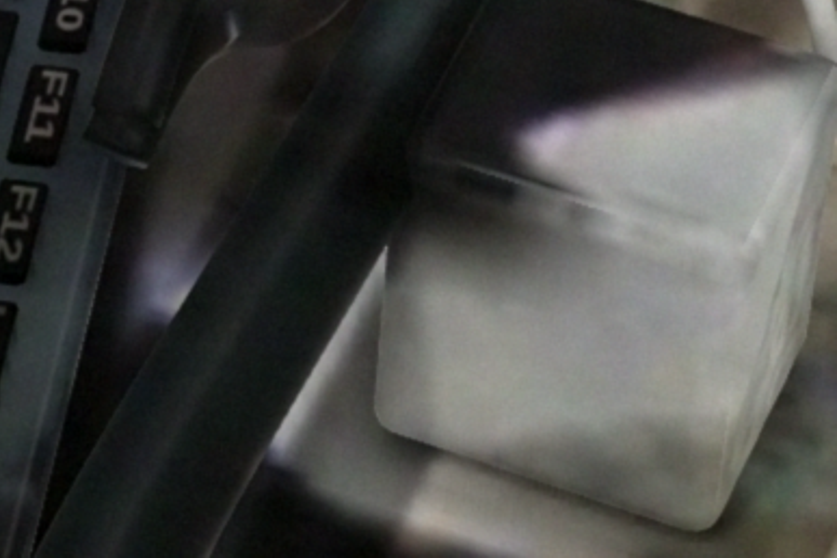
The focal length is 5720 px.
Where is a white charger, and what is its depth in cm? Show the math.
Pixel: (563, 336)
Edges: (532, 480), (676, 11)
Apparent span = sqrt((676 - 532)**2 + (480 - 11)**2) = 491 px
Real span ~ 5.2 cm
Distance from the camera = focal length * real span / apparent span = 5720 * 5.2 / 491 = 60.6 cm
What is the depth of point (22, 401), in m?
0.593
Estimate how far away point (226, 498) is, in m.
0.549
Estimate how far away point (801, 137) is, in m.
0.586
